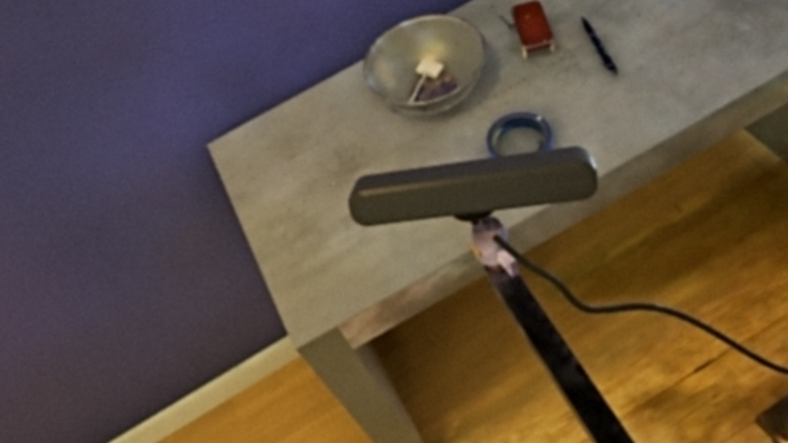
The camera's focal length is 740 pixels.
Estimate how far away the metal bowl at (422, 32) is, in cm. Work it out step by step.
True size ≈ 19.4 cm
Opposite edges: (363, 64), (482, 64)
Size in the image = 482 − 363 = 119 px
Depth = focal length × true size ÷ size in the image = 740 × 19.4 ÷ 119 = 120.6 cm
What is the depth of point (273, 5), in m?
1.167
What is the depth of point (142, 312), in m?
1.501
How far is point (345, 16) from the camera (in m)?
1.243
